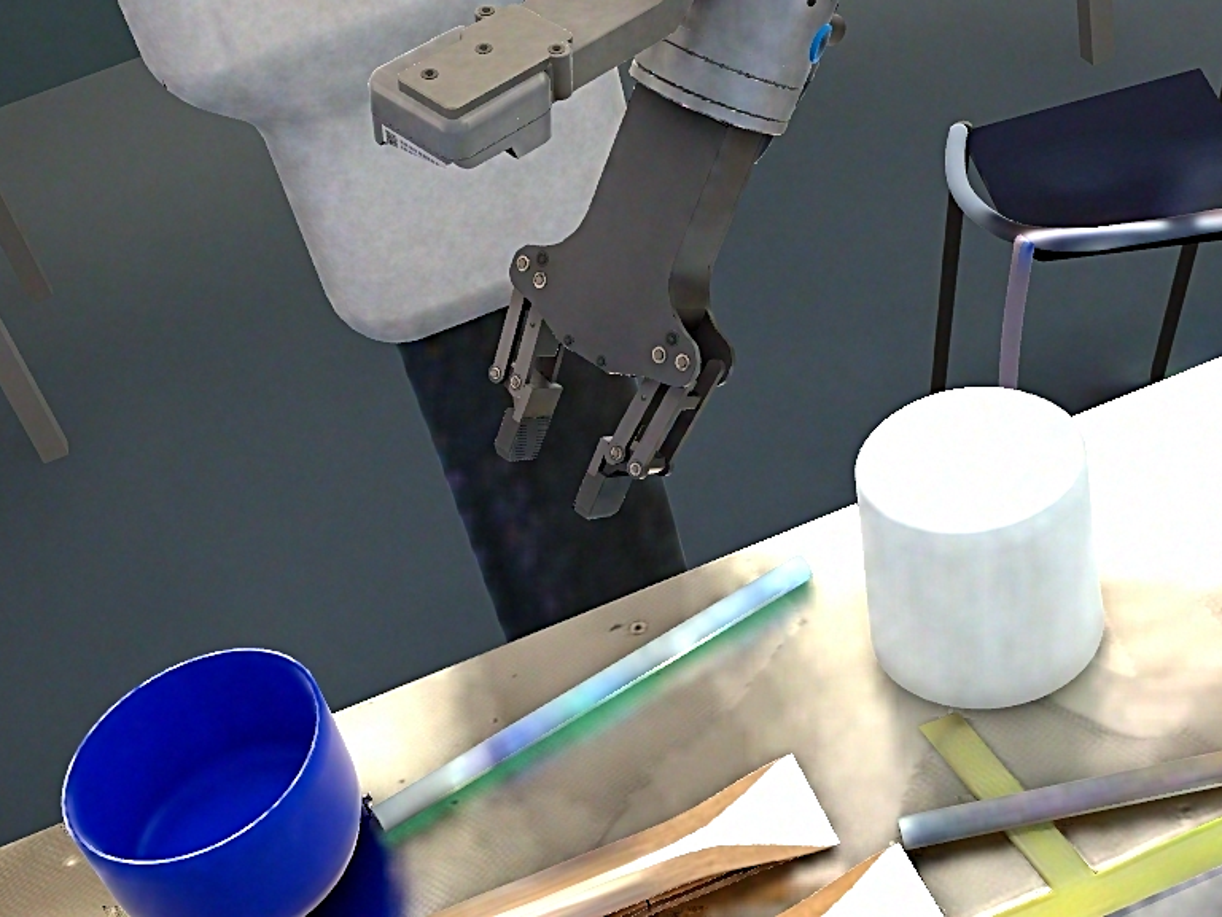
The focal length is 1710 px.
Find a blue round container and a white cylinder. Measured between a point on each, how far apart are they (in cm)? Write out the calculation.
Blue round container: at (260, 822), depth ≈ 68.2 cm
White cylinder: at (1017, 556), depth ≈ 67.6 cm
Offset in the image plane ≈ 31.8 cm
Depth offset = 68.2 − 67.6 = 0.6 cm
Total distance = √(offset in the image plane² + depth offset²) = √(31.8² + 0.6²) = 31.8 cm
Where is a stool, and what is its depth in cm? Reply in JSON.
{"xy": [1141, 152], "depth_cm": 164.5}
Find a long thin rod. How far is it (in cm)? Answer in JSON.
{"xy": [1125, 780], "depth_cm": 66.6}
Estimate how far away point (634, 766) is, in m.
0.750
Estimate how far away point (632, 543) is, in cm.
104.3
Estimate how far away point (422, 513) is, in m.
2.330
